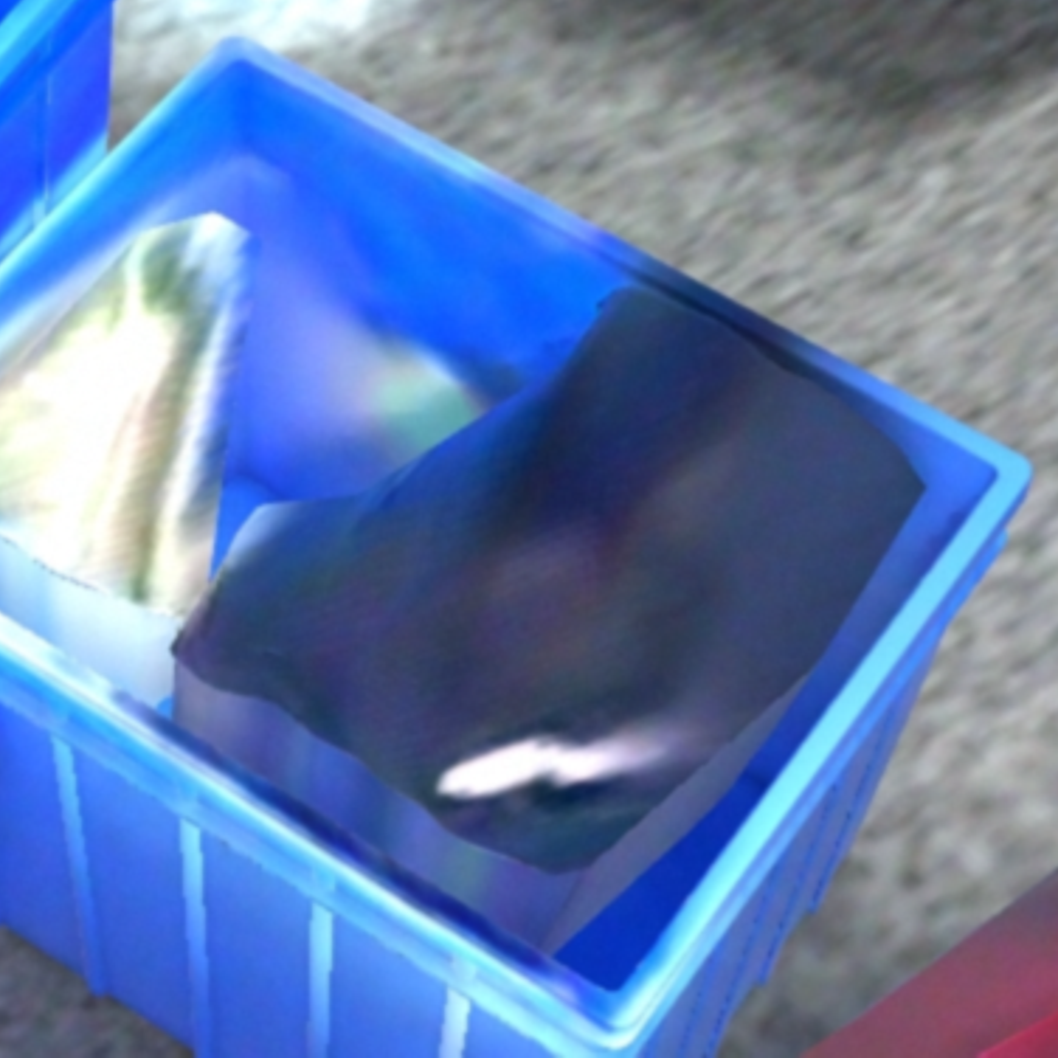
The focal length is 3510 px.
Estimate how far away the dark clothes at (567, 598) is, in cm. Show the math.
Actual span ≈ 32.7 cm
Edges: (382, 480), (773, 730)
Apparent span = √((773 − 382)² + (730 − 480)²) = 464 px
Distance from the camera = focal length × actual span / apparent span = 3510 × 32.7 / 464 = 247.4 cm
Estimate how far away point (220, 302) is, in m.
2.638
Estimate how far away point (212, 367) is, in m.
2.602
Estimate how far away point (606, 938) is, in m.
2.846
